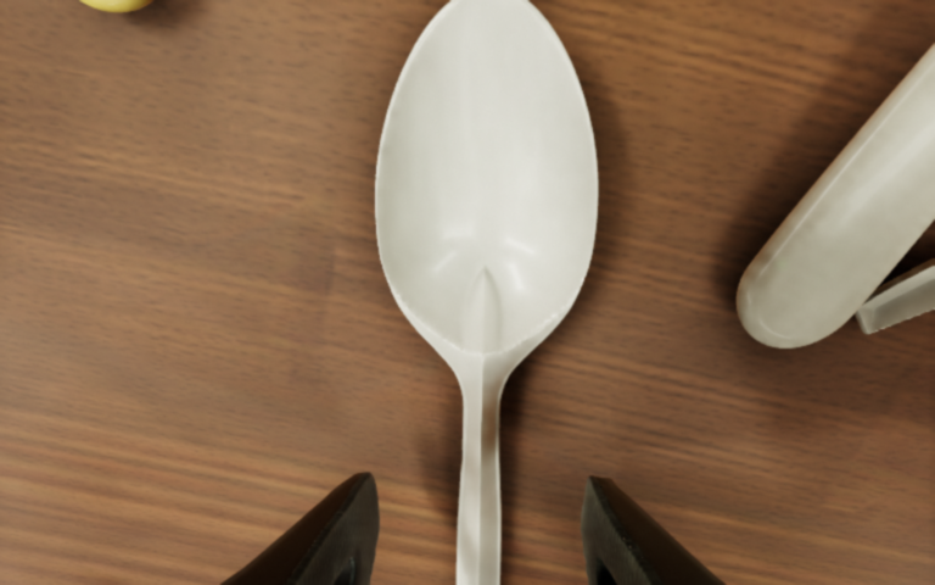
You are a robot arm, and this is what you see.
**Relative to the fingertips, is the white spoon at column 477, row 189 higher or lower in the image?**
Higher

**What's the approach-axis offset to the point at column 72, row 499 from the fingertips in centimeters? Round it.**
2 cm

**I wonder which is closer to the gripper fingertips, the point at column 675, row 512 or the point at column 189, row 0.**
The point at column 675, row 512

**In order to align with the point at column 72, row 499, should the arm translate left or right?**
Left

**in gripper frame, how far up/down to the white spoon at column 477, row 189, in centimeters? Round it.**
6 cm up

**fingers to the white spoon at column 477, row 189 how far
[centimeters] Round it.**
6 cm

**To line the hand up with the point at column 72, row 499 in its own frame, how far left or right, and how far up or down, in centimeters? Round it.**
11 cm left, then 2 cm down

